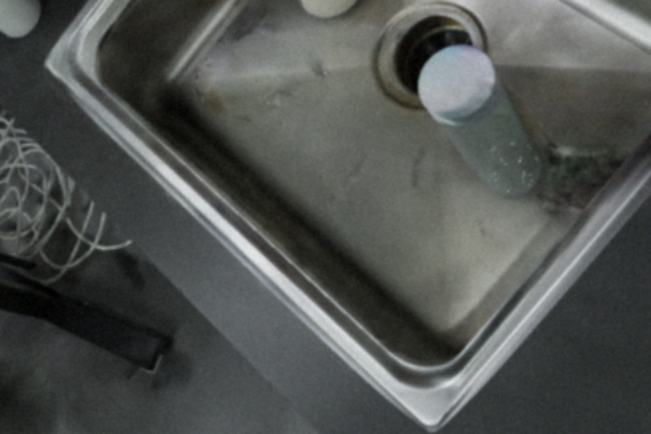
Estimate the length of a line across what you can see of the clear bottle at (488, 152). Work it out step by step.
Real size ≈ 5.5 cm
Opposite edges: (468, 164), (527, 130)
Size in the image = sqrt((527 - 468)^2 + (164 - 130)^2) = 68 px
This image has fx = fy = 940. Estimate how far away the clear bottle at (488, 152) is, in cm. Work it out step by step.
Depth = focal length * real size / size in the image = 940 * 5.5 / 68 = 76.0 cm
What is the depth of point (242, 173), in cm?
98.2
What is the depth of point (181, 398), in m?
1.797
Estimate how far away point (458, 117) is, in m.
0.675
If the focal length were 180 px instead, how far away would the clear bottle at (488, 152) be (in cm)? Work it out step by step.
Depth = focal length * real size / size in the image = 180 * 5.5 / 68 = 14.6 cm
